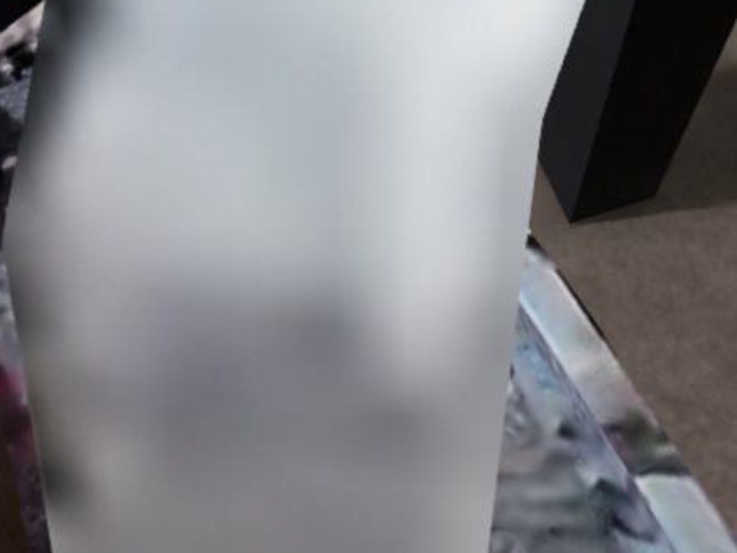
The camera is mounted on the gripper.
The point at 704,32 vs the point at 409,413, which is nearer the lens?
point at 409,413
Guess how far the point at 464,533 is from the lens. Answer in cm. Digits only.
9.4
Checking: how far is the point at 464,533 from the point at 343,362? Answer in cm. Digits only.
2.8
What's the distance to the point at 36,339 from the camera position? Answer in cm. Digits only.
8.6
